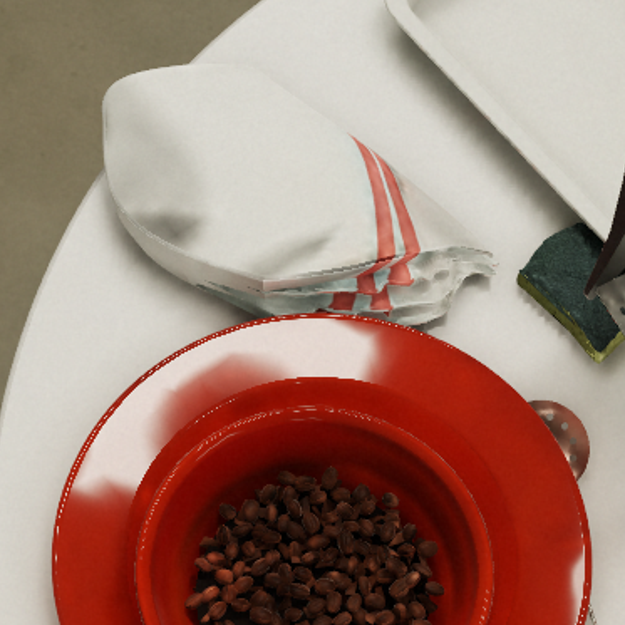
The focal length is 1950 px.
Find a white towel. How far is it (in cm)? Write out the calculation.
Pixel: (233, 149)
Opposite edges: (105, 95), (428, 320)
Apparent size = √((428 − 105)² + (320 − 95)²) = 394 px
Physical size ≈ 21.9 cm
Depth = focal length × physical size ÷ apparent size = 1950 × 21.9 ÷ 394 = 108.4 cm
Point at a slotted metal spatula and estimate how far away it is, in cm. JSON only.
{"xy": [609, 294], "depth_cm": 91.5}
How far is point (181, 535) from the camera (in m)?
0.920
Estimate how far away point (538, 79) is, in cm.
112.2
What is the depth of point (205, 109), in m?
1.058
